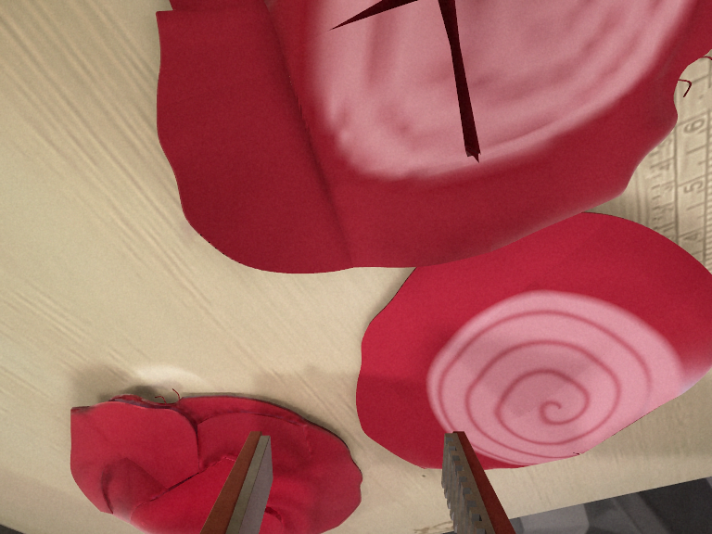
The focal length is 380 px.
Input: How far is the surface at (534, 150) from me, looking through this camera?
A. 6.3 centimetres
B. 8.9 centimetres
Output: B
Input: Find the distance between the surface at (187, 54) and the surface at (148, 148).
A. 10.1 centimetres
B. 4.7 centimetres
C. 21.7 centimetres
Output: B
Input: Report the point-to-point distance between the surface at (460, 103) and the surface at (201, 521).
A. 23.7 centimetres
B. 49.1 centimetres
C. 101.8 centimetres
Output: A
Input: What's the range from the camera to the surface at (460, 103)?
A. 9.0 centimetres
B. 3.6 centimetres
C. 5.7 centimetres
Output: A
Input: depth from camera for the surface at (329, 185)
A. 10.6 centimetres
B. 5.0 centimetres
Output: A
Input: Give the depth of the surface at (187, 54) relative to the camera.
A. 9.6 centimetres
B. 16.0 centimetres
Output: A
